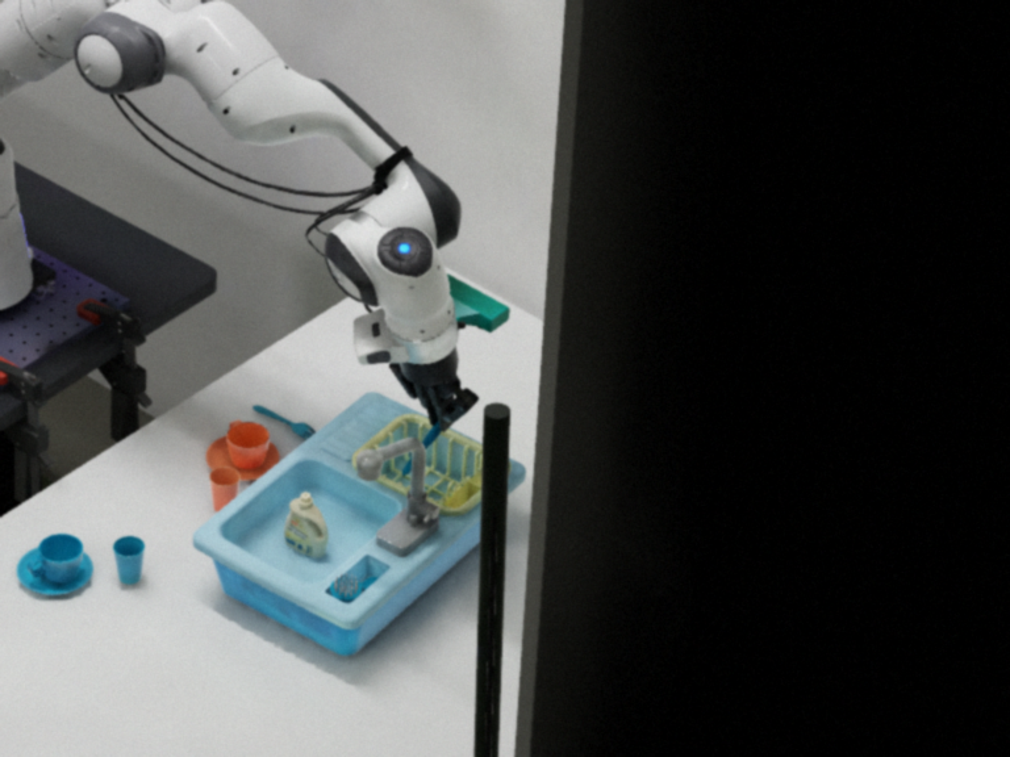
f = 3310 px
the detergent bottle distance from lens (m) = 4.3
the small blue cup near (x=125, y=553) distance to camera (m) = 4.3
